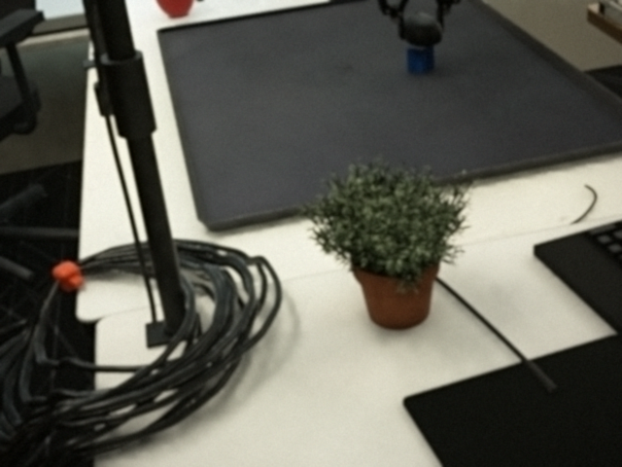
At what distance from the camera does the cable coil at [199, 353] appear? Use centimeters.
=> 83.8
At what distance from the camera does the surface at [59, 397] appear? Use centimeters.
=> 82.1
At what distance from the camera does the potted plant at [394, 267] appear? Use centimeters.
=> 81.6
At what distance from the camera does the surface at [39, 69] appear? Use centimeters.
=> 295.2
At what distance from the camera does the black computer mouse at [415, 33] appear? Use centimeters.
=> 140.8
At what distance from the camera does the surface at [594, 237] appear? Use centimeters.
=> 97.1
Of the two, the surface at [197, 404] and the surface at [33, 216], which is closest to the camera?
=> surface at [197, 404]
